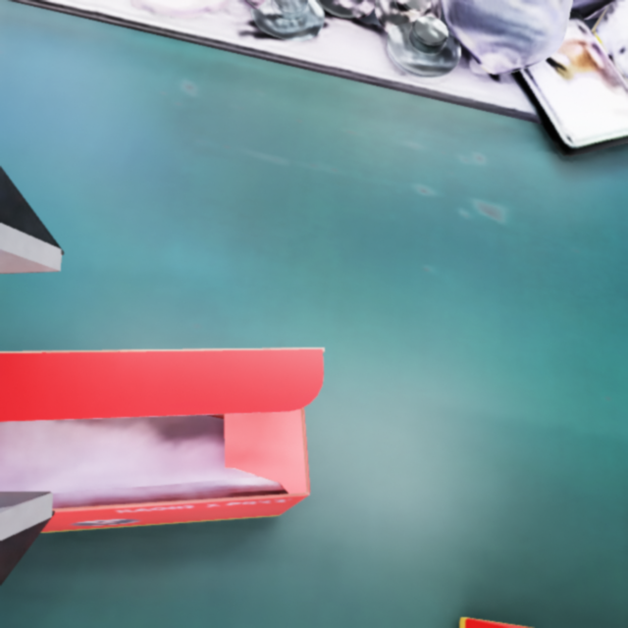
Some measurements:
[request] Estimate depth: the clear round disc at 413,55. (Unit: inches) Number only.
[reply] 15.0
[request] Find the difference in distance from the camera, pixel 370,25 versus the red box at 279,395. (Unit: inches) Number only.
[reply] 9.8
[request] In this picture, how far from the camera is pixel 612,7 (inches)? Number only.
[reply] 17.5
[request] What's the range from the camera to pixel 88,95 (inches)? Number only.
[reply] 13.4
